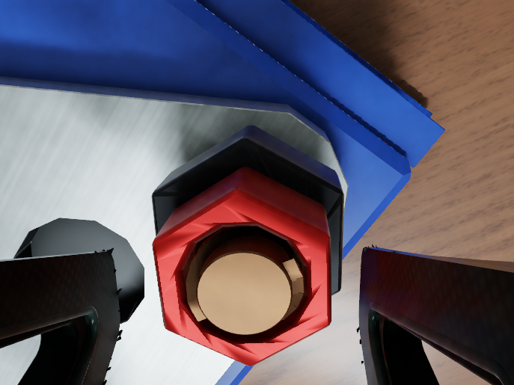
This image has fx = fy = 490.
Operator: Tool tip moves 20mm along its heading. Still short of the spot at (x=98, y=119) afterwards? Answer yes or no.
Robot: yes
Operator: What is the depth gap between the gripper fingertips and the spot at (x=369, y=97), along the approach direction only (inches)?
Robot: 2.3
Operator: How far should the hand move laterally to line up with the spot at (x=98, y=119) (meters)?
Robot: 0.036 to the left
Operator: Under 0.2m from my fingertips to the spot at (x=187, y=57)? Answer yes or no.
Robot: yes
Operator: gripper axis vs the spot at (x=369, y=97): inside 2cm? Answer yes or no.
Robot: no
